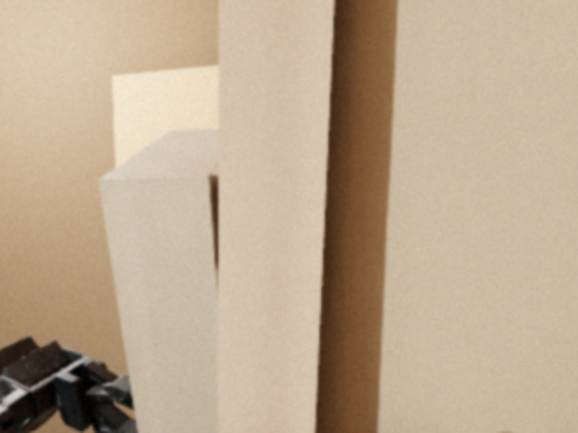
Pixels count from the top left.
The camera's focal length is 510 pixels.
Question: camera to the spot at pixel (x=437, y=133) distance pls
A rough figure will do.
Answer: Looks like 11 cm.

Question: Tell me how far into the scene the spot at pixel (x=395, y=203) sits, measured from the camera. A rough figure will do.
Answer: The spot at pixel (x=395, y=203) sits about 11 cm away.

Question: Tell me how much more distant the spot at pixel (x=189, y=381) is than the spot at pixel (x=566, y=299). A rough figure will do.
Answer: by 31 cm

Question: Kindly provide the distance between the spot at pixel (x=437, y=133) and the spot at pixel (x=449, y=292). A rough figure will do.
Answer: Close to 3 cm.

Question: How far into the scene is the spot at pixel (x=337, y=133), counting from the camera? A rough figure will do.
Answer: 11 cm.

Question: Report the depth value at the spot at pixel (x=273, y=95). A rough figure will do.
Answer: About 10 cm from the camera.

Question: depth from camera for the spot at pixel (x=449, y=292)
A rough figure will do.
Answer: It's roughly 11 cm from the lens.

Question: How far apart, point to point, are the spot at pixel (x=566, y=299) and the spot at pixel (x=189, y=381)? A rough figure will do.
Answer: roughly 37 cm

